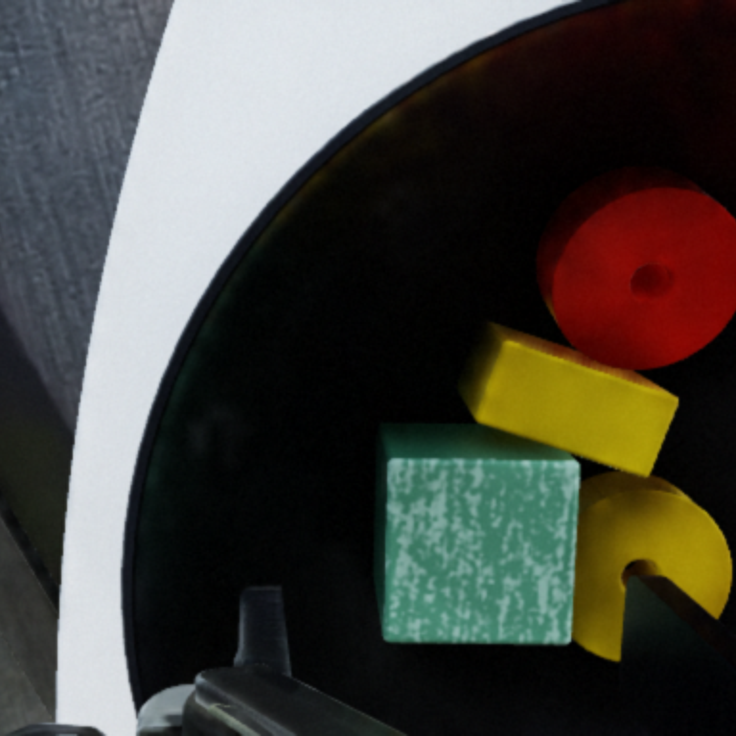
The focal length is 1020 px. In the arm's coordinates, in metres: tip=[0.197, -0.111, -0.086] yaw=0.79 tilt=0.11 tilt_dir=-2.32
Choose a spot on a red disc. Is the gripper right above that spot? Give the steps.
Red disc: pixel (572, 257)
Going straight down, the gripper lands at: (449, 616)
Offset right in the picture: about 0.019 m
Offset up in the picture: about 0.061 m
Picture right, in the arm's axes = (cos(yaw), sin(yaw)) = (cos(0.79), sin(0.79)) = (0.704, 0.710)
Picture up, in the arm's axes = (-sin(yaw), cos(yaw)) = (-0.710, 0.704)
Move = offset right * picture right + offset up * picture up = 0.019 * (0.704, 0.710) + 0.061 * (-0.710, 0.704) = (-0.030, 0.056) m
New position = tip + move = (0.197, -0.111) + (-0.030, 0.056) = (0.167, -0.055) m
Length of the move = sqrt((-0.030)^2 + 0.056^2) = 0.064 m
Lined up (within 0.02 m)? 0.064 >= 0.02, so no
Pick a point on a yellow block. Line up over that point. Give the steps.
Yellow block: pixel (510, 380)
Going straight down, the gripper lands at: (449, 616)
Offset right in the picture: about 0.009 m
Offset up in the picture: about 0.041 m
Picture right, in the arm's axes = (cos(yaw), sin(yaw)) = (cos(0.79), sin(0.79)) = (0.704, 0.710)
Picture up, in the arm's axes = (-sin(yaw), cos(yaw)) = (-0.710, 0.704)
Move = offset right * picture right + offset up * picture up = 0.009 * (0.704, 0.710) + 0.041 * (-0.710, 0.704) = (-0.023, 0.035) m
New position = tip + move = (0.197, -0.111) + (-0.023, 0.035) = (0.174, -0.076) m
Length of the move = sqrt((-0.023)^2 + 0.035^2) = 0.042 m
Lined up before moving (within 0.02 m)? 0.042 >= 0.02, so no
